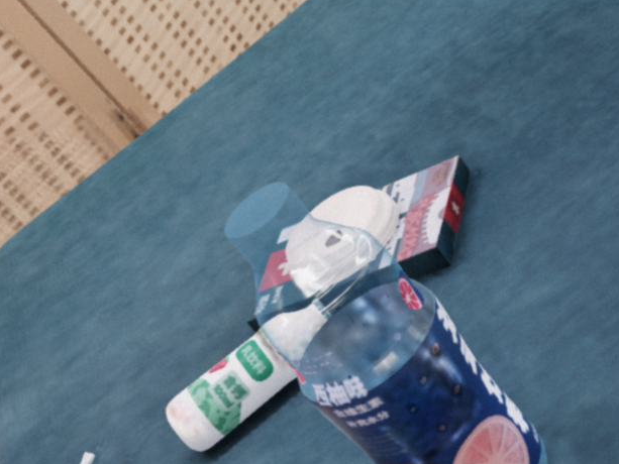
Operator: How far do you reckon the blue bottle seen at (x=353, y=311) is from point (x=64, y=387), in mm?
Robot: 518 millimetres
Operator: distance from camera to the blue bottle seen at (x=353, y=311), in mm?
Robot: 571 millimetres
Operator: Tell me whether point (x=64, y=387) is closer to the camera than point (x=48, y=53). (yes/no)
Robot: Yes
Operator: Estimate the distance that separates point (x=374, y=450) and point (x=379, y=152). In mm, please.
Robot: 428 millimetres
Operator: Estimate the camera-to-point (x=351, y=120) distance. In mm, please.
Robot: 1081 millimetres
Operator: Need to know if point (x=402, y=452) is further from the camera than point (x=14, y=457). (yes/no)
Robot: No
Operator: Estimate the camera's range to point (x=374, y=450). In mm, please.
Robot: 612 millimetres
